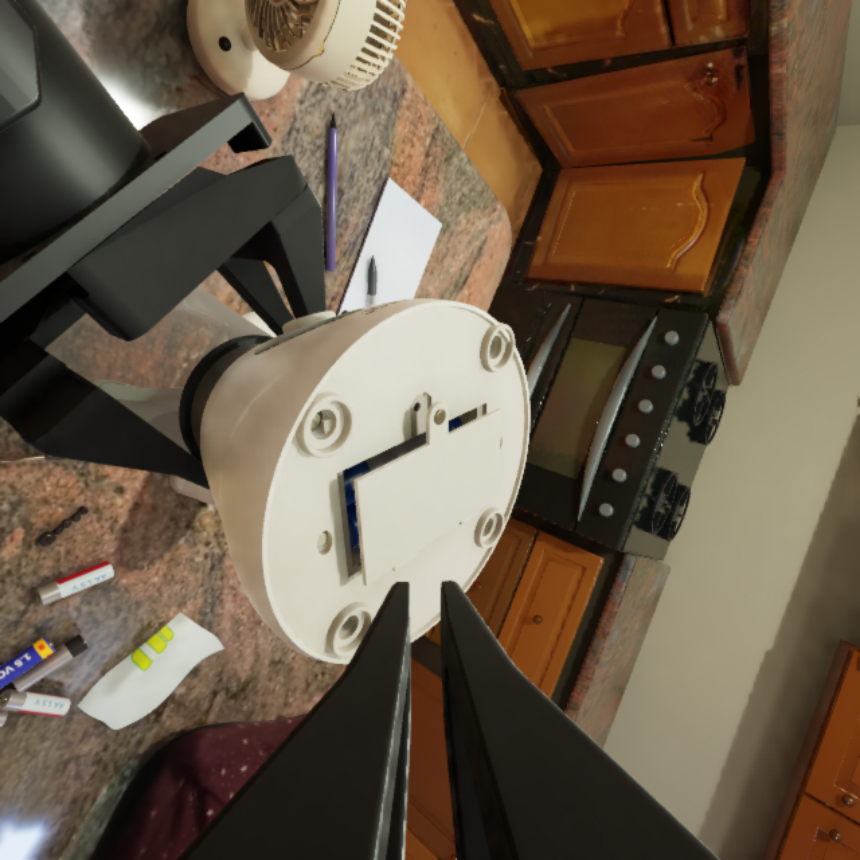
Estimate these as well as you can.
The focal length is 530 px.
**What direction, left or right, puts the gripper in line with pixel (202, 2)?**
Left

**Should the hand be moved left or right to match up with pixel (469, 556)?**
Right

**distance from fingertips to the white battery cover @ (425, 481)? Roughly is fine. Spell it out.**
Four centimetres

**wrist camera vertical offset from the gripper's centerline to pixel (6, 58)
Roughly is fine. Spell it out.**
Up: ten centimetres

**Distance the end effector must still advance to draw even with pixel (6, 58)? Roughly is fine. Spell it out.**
Five centimetres

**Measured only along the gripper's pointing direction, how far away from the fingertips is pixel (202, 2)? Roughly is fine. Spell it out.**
Thirty-seven centimetres

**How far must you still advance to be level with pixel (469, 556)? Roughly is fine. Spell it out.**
Six centimetres

